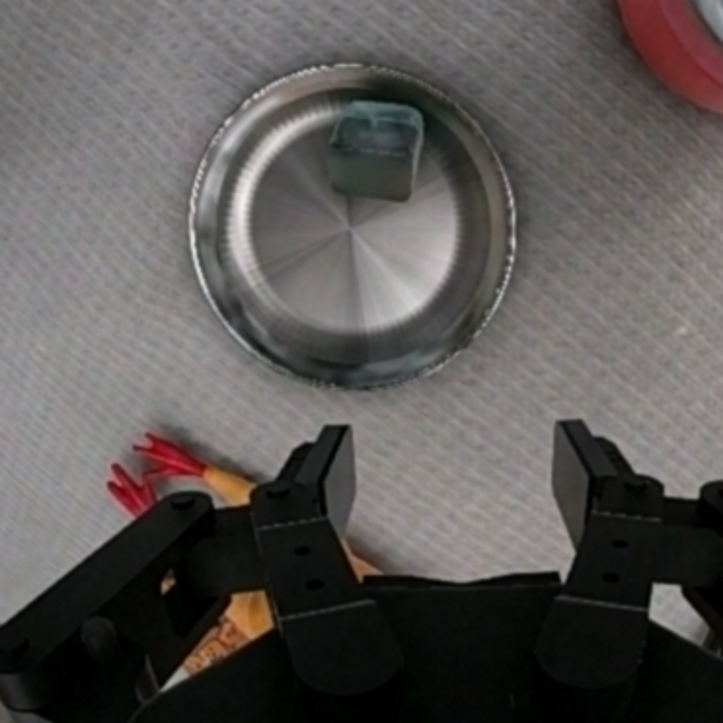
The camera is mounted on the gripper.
**Question:** How far off is point (412, 55) from the yellow rubber chicken at (143, 495)?
**Answer:** 24.7 cm

**Question:** Estimate the camera's range to the yellow rubber chicken at (143, 495).
**Answer:** 29.1 cm

**Question:** Between point (162, 28) and point (121, 260), what's closest to the camera?
**Answer:** point (162, 28)

**Question:** Could you tell me how far apart point (614, 342) and point (162, 28) really are?
**Answer:** 24.6 cm

**Question:** Estimate the camera's range to point (412, 55).
**Answer:** 21.5 cm

**Question:** Looking at this photo, what's the depth of point (451, 314)?
**Answer:** 24.5 cm

